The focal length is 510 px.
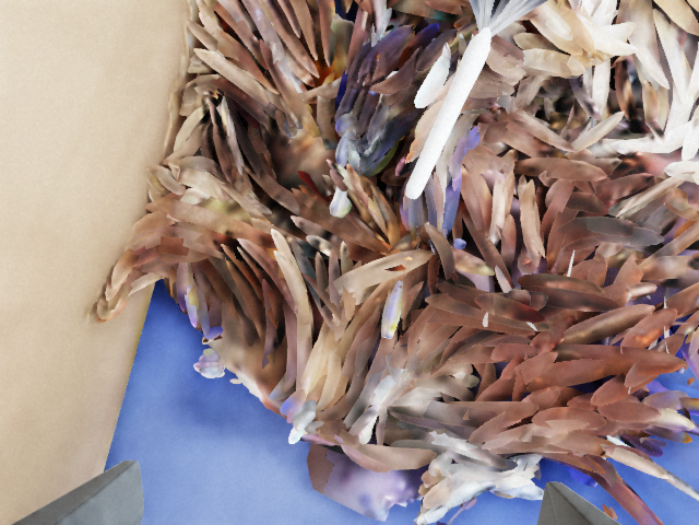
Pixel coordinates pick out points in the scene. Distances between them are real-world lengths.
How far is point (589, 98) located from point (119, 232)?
21.2 centimetres

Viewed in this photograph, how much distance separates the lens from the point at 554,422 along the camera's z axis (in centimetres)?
18.3

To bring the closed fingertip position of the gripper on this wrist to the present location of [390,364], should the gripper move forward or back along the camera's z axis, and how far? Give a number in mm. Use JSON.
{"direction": "forward", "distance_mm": 84}

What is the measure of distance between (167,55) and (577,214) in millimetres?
199

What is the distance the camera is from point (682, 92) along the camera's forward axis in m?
0.217

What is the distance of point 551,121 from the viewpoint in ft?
0.751

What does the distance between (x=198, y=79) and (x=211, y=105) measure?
0.020 metres

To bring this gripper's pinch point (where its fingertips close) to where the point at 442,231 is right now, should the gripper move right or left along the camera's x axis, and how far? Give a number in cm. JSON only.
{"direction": "right", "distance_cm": 3.5}

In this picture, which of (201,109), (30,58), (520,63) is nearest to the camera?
(30,58)

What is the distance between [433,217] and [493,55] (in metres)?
0.060

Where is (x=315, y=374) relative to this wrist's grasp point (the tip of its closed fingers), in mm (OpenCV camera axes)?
(-12, -6, 89)

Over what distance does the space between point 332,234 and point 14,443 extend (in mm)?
135

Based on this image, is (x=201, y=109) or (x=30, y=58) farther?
(x=201, y=109)

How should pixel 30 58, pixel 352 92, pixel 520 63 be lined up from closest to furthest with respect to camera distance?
pixel 30 58 → pixel 520 63 → pixel 352 92

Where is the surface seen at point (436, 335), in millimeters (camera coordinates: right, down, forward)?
(32, 27, 186)

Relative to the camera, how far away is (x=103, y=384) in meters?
0.223

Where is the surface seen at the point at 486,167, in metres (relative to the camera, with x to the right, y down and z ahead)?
(0.058, -0.040, 0.213)

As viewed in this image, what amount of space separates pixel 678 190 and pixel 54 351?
0.258m

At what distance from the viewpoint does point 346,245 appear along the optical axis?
0.195m

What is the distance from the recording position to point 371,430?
21.1 centimetres

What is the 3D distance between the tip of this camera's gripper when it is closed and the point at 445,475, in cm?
10.9

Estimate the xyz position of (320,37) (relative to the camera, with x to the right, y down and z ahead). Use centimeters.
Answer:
(-1.3, -10.1, 22.8)

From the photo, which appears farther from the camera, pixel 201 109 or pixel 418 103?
pixel 201 109

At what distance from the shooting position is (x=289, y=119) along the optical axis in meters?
0.233

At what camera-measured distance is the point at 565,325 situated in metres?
0.202

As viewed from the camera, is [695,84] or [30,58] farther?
[695,84]

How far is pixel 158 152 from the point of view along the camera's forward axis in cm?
24.1
